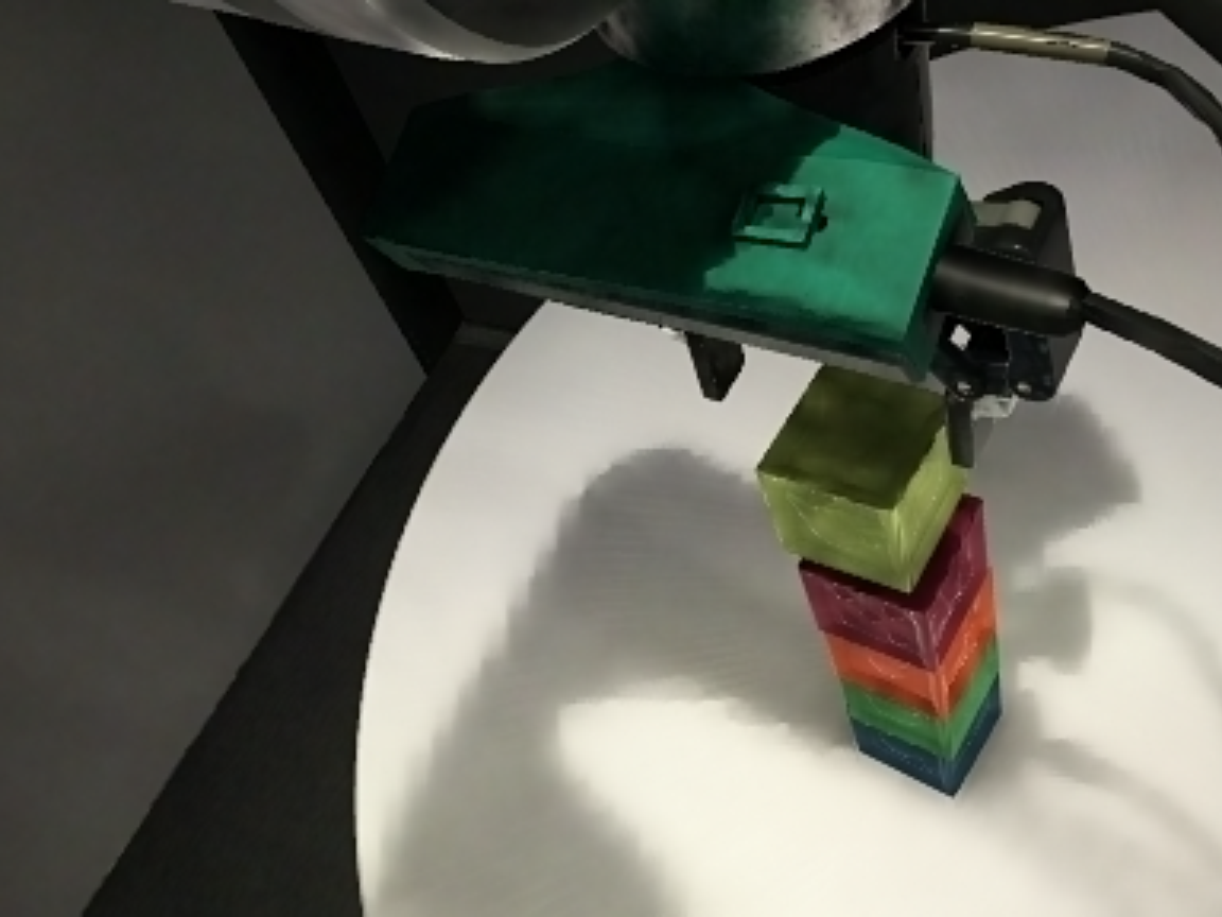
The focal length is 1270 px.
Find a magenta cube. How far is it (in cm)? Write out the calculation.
Position in the image: (879, 628)
Opposite edges: (825, 633), (988, 567)
Size in the image = √((988 − 825)² + (633 − 567)²) = 176 px
True size ≈ 7.2 cm
Distance from the camera = focal length × true size ÷ size in the image = 1270 × 7.2 ÷ 176 = 52.0 cm
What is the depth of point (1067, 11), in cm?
116.4
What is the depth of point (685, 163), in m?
0.261
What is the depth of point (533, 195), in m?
0.276
